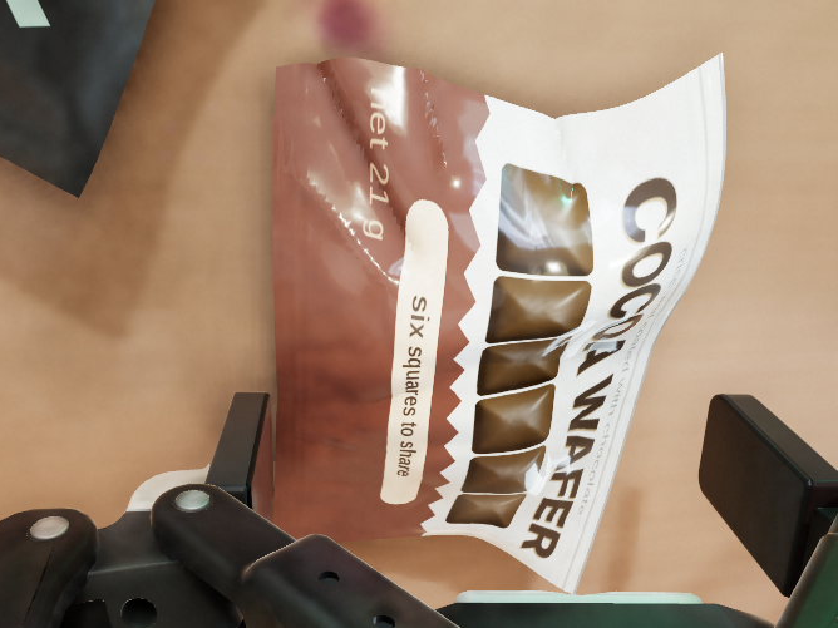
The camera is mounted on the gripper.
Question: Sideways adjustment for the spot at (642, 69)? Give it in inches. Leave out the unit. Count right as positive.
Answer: 1.3

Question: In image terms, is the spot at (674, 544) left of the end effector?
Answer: no

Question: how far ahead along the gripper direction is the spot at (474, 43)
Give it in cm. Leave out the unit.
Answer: 0.7

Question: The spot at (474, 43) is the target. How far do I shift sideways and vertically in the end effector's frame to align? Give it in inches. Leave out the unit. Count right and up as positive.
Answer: [-0.1, 2.8]

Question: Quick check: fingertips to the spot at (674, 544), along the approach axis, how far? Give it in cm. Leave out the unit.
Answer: 2.4

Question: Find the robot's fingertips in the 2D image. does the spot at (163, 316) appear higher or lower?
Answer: higher

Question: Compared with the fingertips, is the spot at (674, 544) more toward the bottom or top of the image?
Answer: bottom

